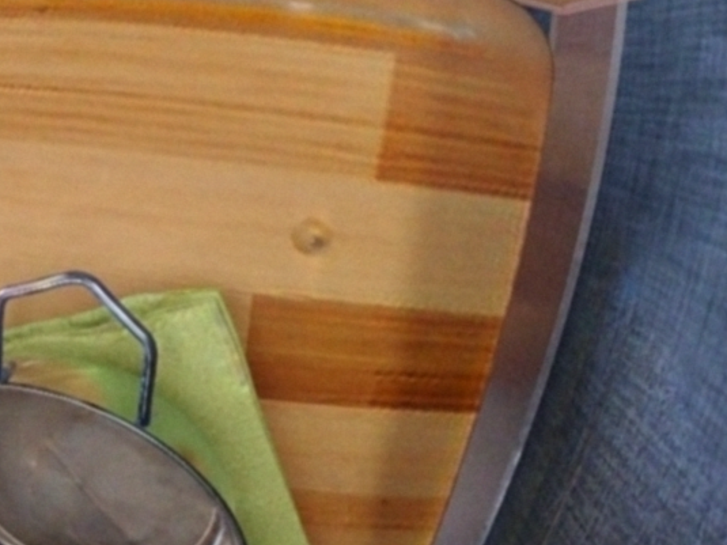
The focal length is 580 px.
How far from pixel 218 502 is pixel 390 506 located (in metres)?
0.07

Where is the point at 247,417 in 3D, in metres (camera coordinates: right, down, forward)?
(-0.029, 0.038, 0.144)

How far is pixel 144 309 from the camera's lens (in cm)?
13.5

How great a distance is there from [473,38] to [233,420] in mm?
113

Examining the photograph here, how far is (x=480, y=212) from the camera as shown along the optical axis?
145mm

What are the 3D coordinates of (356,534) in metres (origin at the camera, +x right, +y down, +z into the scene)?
(0.000, 0.083, 0.172)

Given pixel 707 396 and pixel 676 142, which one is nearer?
pixel 707 396

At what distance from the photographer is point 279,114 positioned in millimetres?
130

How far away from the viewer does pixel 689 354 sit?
0.16 metres

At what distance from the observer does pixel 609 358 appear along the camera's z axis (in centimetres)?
20.5

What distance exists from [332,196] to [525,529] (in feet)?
0.62

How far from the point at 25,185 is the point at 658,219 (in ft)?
0.64

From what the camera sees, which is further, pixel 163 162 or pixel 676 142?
pixel 676 142

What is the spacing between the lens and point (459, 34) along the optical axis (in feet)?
0.43

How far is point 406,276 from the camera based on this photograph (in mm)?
147

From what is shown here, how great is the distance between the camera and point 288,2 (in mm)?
122
